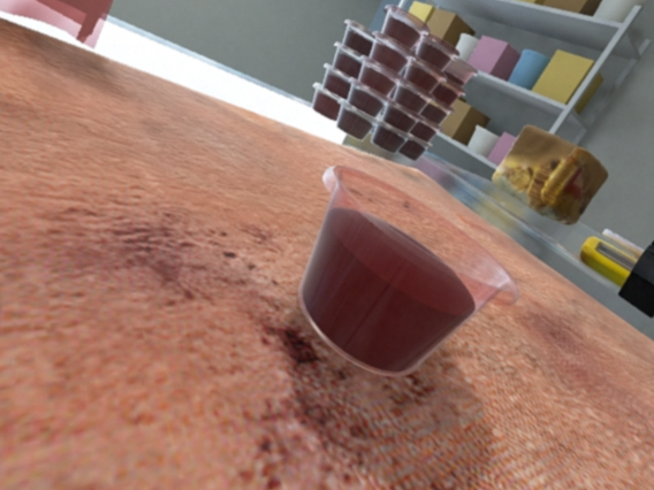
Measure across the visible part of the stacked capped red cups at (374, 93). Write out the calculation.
True size ≈ 13.7 cm
Edges: (332, 65), (436, 134)
Size in the image = √((436 - 332)² + (134 - 65)²) = 125 px
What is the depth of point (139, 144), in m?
0.108
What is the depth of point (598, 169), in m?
0.650
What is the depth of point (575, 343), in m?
0.140
